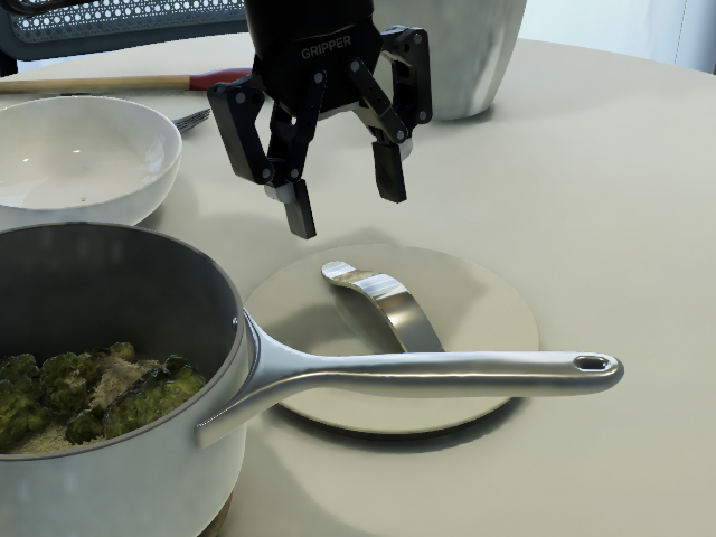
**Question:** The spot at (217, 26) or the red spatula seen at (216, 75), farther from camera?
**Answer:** the spot at (217, 26)

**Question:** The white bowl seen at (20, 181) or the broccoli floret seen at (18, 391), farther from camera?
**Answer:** the white bowl

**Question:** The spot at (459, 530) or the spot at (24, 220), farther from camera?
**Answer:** the spot at (24, 220)

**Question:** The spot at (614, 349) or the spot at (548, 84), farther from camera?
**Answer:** the spot at (548, 84)

